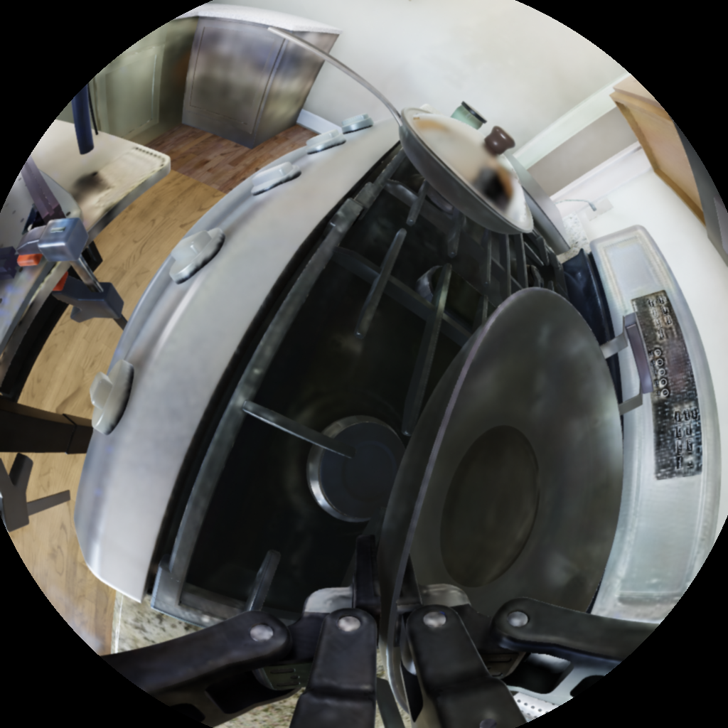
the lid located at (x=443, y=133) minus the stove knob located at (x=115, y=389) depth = 130 mm
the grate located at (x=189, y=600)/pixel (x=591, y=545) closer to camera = the grate located at (x=189, y=600)
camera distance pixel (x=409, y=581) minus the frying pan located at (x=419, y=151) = -193 mm
